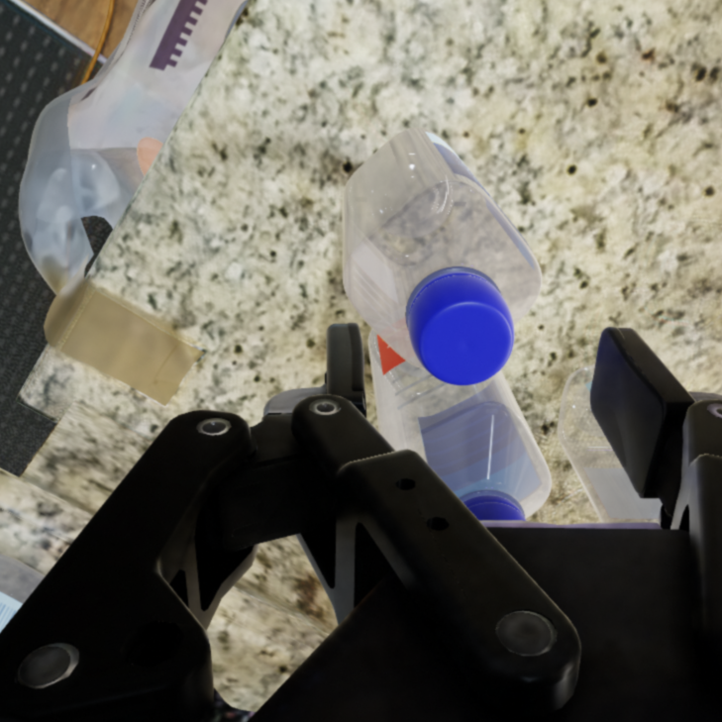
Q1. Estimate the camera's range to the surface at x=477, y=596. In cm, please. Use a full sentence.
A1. The surface at x=477, y=596 has a depth from the camera of 7.6cm.

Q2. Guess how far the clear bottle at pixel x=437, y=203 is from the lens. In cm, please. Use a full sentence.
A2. In this image, the depth of the clear bottle at pixel x=437, y=203 is roughly 23.0cm.

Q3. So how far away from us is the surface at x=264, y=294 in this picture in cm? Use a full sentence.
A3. The picture puts the surface at x=264, y=294 at a depth of 38.6cm.

